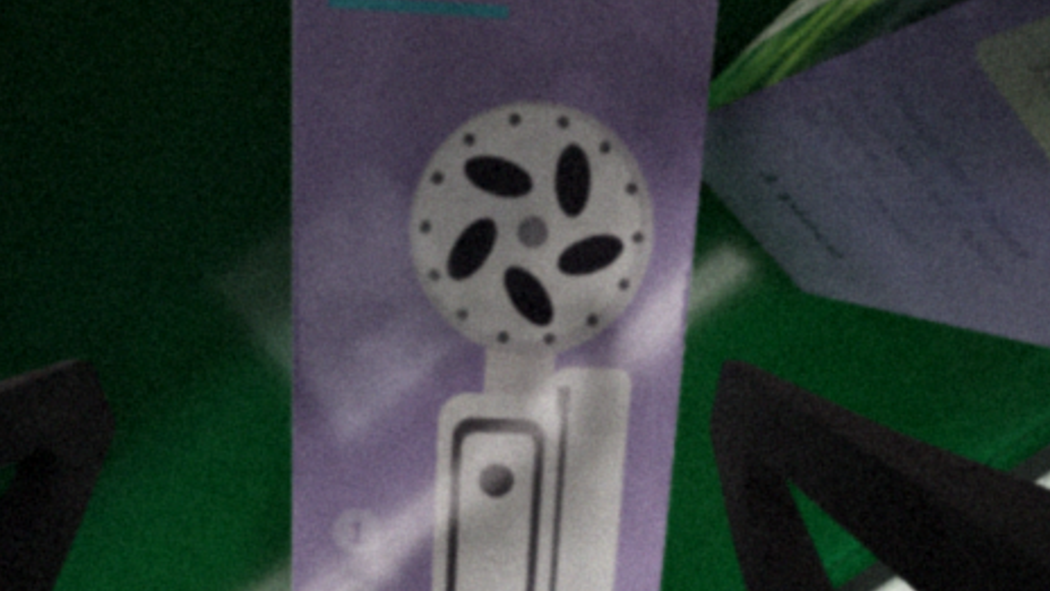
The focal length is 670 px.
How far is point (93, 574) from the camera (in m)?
0.210
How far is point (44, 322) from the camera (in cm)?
19.6
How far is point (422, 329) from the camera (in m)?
0.134
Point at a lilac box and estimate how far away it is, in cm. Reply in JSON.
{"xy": [512, 560], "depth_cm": 14.3}
